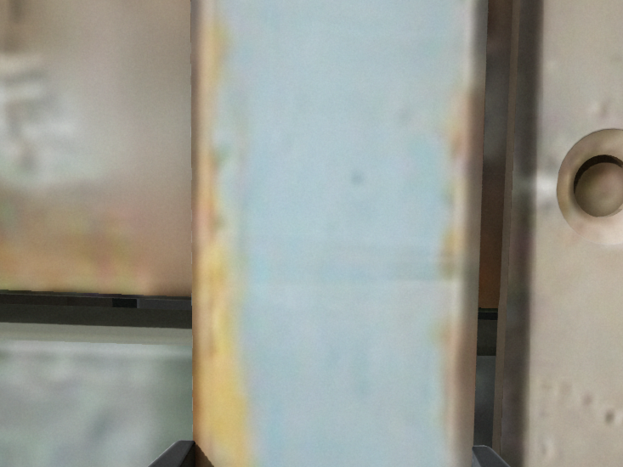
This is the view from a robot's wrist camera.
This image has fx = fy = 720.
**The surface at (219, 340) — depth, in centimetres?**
10.7 cm from the camera.

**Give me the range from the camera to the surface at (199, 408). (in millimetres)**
Around 108 mm.

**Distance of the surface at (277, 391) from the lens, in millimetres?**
Roughly 108 mm from the viewpoint.

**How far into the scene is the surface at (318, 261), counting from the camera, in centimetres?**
It's 10.6 cm away.

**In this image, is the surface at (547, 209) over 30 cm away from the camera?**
no

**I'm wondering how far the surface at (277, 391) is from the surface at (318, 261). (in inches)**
Around 0.8 in.

